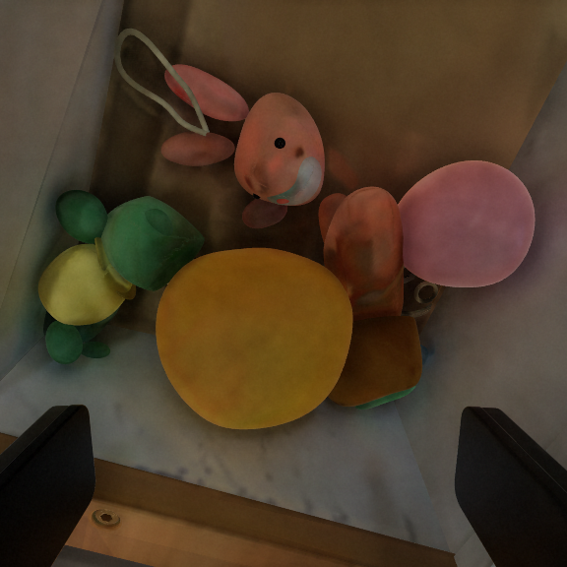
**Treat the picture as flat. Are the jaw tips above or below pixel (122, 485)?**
Above.

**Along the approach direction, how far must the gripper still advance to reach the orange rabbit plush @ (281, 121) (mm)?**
~41 mm.

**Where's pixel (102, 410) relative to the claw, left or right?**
Left.

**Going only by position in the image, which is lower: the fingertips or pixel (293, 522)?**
Pixel (293, 522).

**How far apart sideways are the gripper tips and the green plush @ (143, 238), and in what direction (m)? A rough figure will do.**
Left by 0.04 m.

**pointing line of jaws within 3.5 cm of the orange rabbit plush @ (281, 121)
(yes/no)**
No.

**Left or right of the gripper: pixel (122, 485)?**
Left.

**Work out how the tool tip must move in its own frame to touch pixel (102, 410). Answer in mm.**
Left by 54 mm / down by 17 mm / forward by 33 mm.

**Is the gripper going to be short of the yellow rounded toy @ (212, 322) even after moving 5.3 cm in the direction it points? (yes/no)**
No.

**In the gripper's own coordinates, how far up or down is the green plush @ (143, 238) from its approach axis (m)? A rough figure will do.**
Up by 0.04 m.

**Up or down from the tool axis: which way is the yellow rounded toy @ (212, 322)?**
Up.

